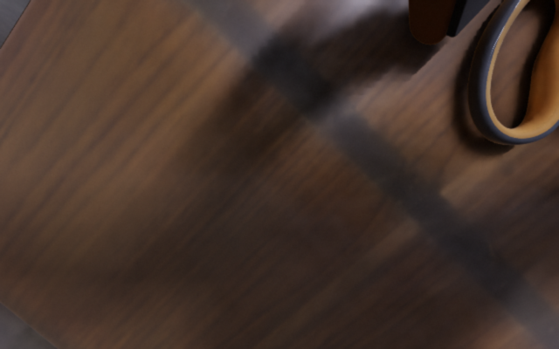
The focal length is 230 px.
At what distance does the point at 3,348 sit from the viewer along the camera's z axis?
14.3 cm

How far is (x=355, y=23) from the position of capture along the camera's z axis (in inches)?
4.23

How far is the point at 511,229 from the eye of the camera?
119mm

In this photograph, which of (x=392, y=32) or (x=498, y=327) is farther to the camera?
(x=498, y=327)

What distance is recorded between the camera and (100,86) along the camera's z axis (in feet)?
0.39

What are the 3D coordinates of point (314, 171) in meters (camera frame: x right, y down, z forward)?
(0.018, -0.002, 0.120)

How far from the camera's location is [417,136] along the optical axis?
0.11 m

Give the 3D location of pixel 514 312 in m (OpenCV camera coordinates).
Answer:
(0.128, 0.076, 0.126)

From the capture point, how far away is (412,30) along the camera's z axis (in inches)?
3.89

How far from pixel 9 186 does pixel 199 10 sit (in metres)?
0.15

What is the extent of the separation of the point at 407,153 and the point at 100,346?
21.8cm

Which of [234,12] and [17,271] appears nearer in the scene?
[234,12]

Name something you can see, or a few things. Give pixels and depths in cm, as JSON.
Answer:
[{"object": "scissors", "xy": [547, 92], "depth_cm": 9.7}]

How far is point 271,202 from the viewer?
12.5 cm

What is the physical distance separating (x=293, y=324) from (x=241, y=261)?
0.05 m

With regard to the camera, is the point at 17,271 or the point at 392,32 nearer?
the point at 392,32

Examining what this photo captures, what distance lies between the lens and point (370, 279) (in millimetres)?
128

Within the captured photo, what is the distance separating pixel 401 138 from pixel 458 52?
4.5 centimetres
